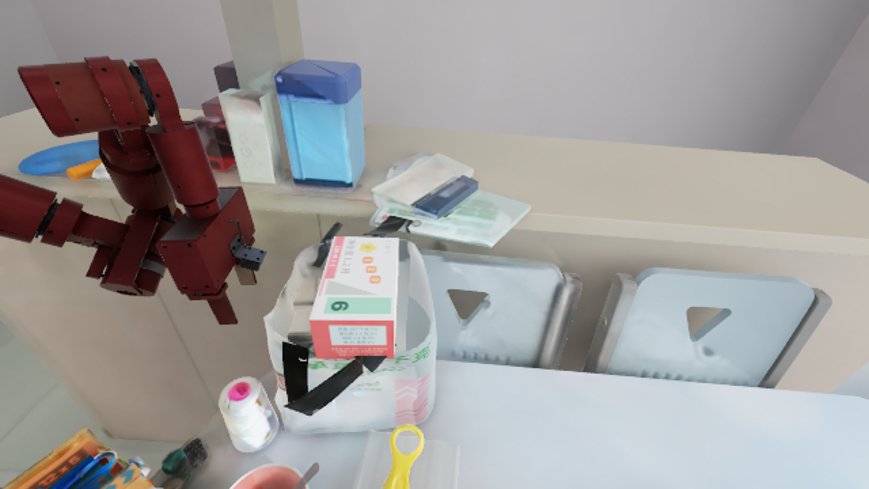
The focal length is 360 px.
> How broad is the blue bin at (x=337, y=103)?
14.2 centimetres.
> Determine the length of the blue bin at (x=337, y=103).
22.6 centimetres.
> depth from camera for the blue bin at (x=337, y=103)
57.7 centimetres.
